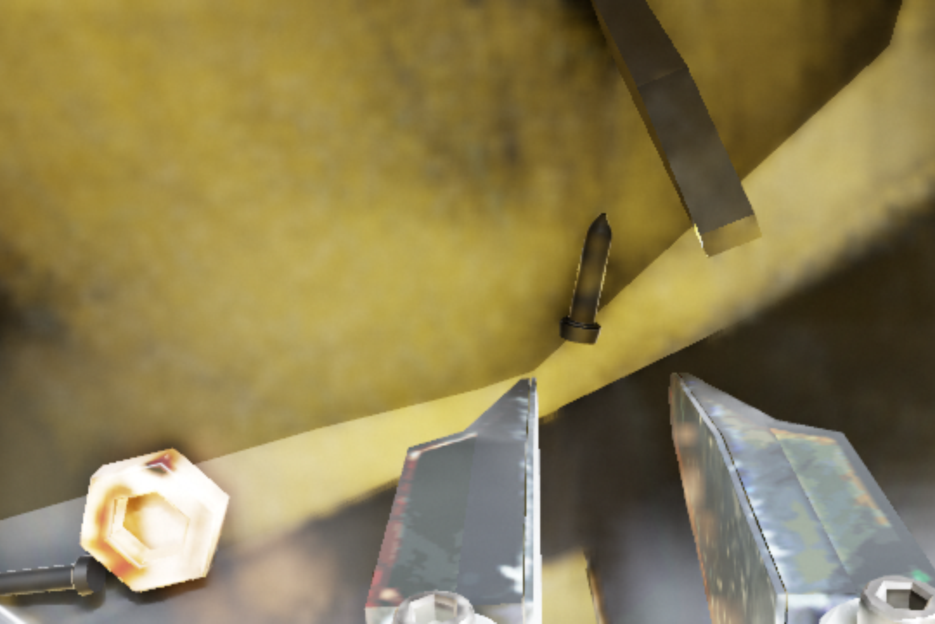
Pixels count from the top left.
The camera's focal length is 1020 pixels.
Do you know how far the fingertips are from point (x=821, y=125)?
1. 7.2 centimetres
2. 15.2 centimetres
3. 1.6 centimetres
4. 3.4 centimetres
1
Would the hand remain short of the short dark screw at (x=589, y=279) following a 2 centimetres forward move along its axis?
1. No
2. Yes
2
Determine whether the long black screw at (x=70, y=578) is positioned to the right of the gripper in the frame.
1. No
2. Yes
1
